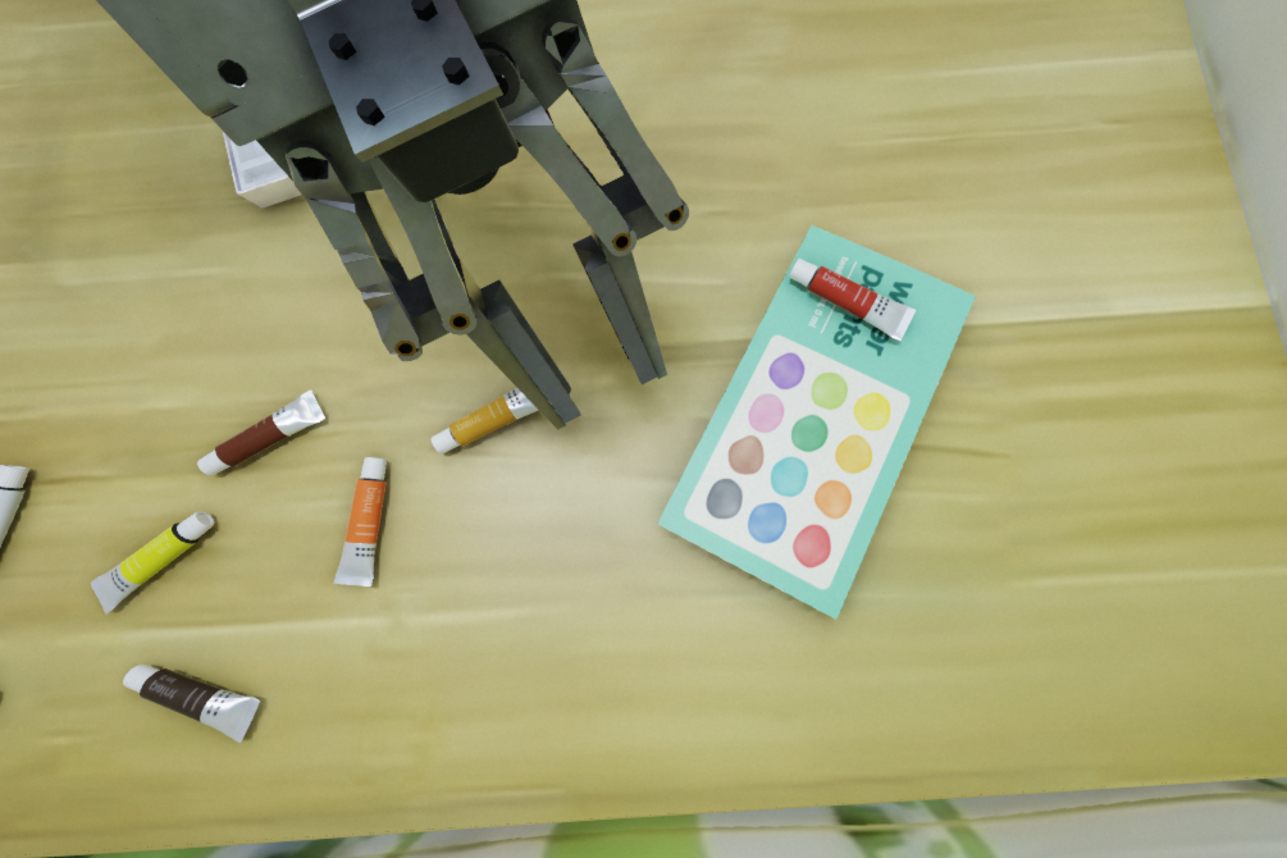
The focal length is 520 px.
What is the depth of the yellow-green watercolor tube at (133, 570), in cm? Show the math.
Actual span ≈ 5.4 cm
Opposite edges: (98, 598), (179, 534)
Span in pixels = √((179 - 98)² + (598 - 534)²) = 103 px
Depth = focal length · actual span / span in pixels = 520 · 5.4 / 103 = 27.3 cm
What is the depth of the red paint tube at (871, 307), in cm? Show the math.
Actual span ≈ 5.3 cm
Opposite edges: (812, 278), (907, 325)
Span in pixels = √((907 - 812)² + (325 - 278)²) = 106 px
Depth = focal length · actual span / span in pixels = 520 · 5.3 / 106 = 26.0 cm
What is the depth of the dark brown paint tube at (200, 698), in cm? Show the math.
Actual span ≈ 5.2 cm
Opposite edges: (151, 676), (250, 722)
Span in pixels = √((250 - 151)² + (722 - 676)²) = 109 px
Depth = focal length · actual span / span in pixels = 520 · 5.2 / 109 = 24.8 cm
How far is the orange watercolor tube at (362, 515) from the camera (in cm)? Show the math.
Actual span ≈ 5.4 cm
Opposite edges: (352, 585), (368, 477)
Span in pixels = √((368 - 352)² + (585 - 477)²) = 109 px
Depth = focal length · actual span / span in pixels = 520 · 5.4 / 109 = 25.8 cm
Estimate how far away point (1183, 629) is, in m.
0.249
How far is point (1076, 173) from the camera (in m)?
0.305
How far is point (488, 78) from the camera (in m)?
0.088
